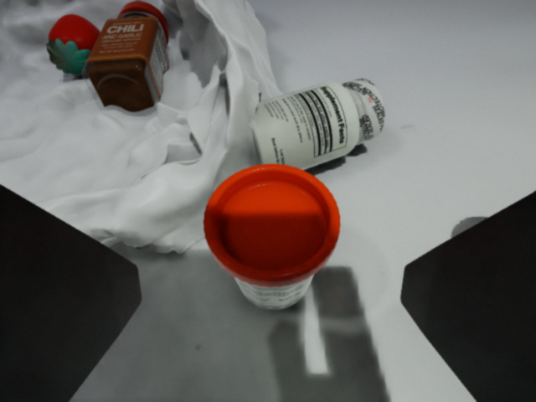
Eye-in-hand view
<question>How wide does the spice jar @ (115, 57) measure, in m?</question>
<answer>0.059m</answer>
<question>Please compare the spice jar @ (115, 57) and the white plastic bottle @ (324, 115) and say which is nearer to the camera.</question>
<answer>The white plastic bottle</answer>
